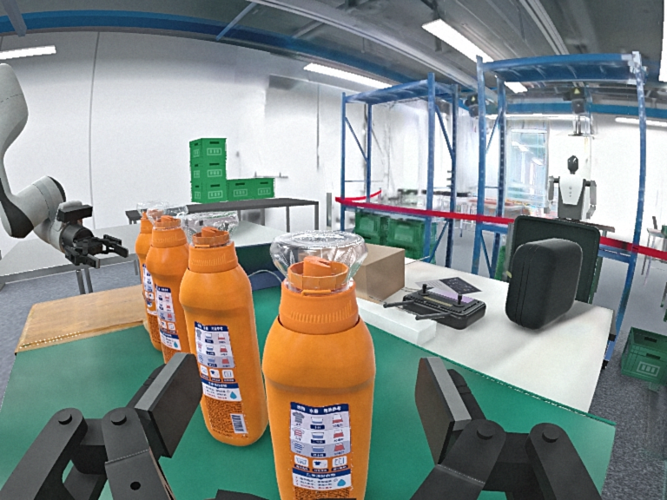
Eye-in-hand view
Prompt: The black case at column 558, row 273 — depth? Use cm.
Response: 66.3 cm

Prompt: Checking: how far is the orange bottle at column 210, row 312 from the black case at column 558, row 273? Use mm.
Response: 758 mm

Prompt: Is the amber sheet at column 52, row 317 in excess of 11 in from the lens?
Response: yes

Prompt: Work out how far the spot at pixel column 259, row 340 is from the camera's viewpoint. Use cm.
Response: 66.4 cm

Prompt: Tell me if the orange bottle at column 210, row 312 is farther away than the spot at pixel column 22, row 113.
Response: no

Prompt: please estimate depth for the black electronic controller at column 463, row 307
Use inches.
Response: 30.2 in

